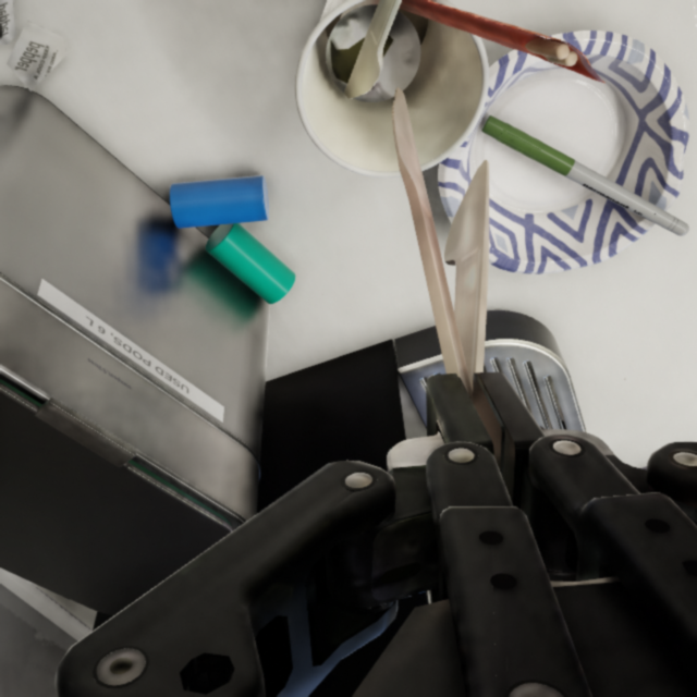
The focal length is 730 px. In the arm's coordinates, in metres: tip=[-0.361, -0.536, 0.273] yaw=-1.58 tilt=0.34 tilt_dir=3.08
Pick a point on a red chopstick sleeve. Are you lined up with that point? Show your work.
Red chopstick sleeve: pixel (558, 48)
Going straight down, the gripper lands at: (378, 40)
Gap right in the image ≈ 0.042 m
Gap up in the image ≈ 0.049 m
Image right, in the arm's axes = (cos(yaw), sin(yaw)) = (cos(-1.58), sin(-1.58)) = (-0.009, -1.000)
Image up, in the arm's axes = (-sin(yaw), cos(yaw)) = (1.000, -0.009)
Move = gap right × image right + gap up × image up = 0.042 × (-0.009, -1.000) + 0.049 × (1.000, -0.009) = (0.049, -0.042) m
New position = tip + move = (-0.361, -0.536) + (0.049, -0.042) = (-0.312, -0.578) m
Length of the move = √(0.049² + (-0.042)²) = 0.065 m
Lined up (within 0.02 m)? 0.065 ≥ 0.02, so no
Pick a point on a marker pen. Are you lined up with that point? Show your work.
Marker pen: pixel (633, 203)
Going straight down, the gripper lands at: (378, 40)
Gap right in the image ≈ 0.163 m
Gap up in the image ≈ -0.107 m
Image right, in the arm's axes = (cos(yaw), sin(yaw)) = (cos(-1.58), sin(-1.58)) = (-0.009, -1.000)
Image up, in the arm's axes = (-sin(yaw), cos(yaw)) = (1.000, -0.009)
Move = gap right × image right + gap up × image up = 0.163 × (-0.009, -1.000) + (-0.107) × (1.000, -0.009) = (-0.108, -0.162) m
New position = tip + move = (-0.361, -0.536) + (-0.108, -0.162) = (-0.469, -0.698) m
Length of the move = √((-0.108)² + (-0.162)²) = 0.195 m
Lined up (within 0.02 m)? 0.195 ≥ 0.02, so no
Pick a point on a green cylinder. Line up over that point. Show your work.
Green cylinder: pixel (233, 242)
Going straight down, the gripper lands at: (378, 40)
Gap right in the image ≈ -0.094 m
Gap up in the image ≈ -0.134 m
Image right, in the arm's axes = (cos(yaw), sin(yaw)) = (cos(-1.58), sin(-1.58)) = (-0.009, -1.000)
Image up, in the arm's axes = (-sin(yaw), cos(yaw)) = (1.000, -0.009)
Move = gap right × image right + gap up × image up = -0.094 × (-0.009, -1.000) + (-0.134) × (1.000, -0.009) = (-0.133, 0.095) m
New position = tip + move = (-0.361, -0.536) + (-0.133, 0.095) = (-0.494, -0.441) m
Length of the move = √((-0.133)² + 0.095²) = 0.163 m
Lined up before moving (within 0.02 m)? 0.163 ≥ 0.02, so no
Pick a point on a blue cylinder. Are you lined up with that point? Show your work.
Blue cylinder: pixel (211, 205)
Going straight down, the gripper lands at: (378, 40)
Gap right in the image ≈ -0.104 m
Gap up in the image ≈ -0.105 m
Image right, in the arm's axes = (cos(yaw), sin(yaw)) = (cos(-1.58), sin(-1.58)) = (-0.009, -1.000)
Image up, in the arm's axes = (-sin(yaw), cos(yaw)) = (1.000, -0.009)
Move = gap right × image right + gap up × image up = -0.104 × (-0.009, -1.000) + (-0.105) × (1.000, -0.009) = (-0.104, 0.105) m
New position = tip + move = (-0.361, -0.536) + (-0.104, 0.105) = (-0.465, -0.431) m
Length of the move = √((-0.104)² + 0.105²) = 0.148 m
Lined up (within 0.02 m)? 0.148 ≥ 0.02, so no
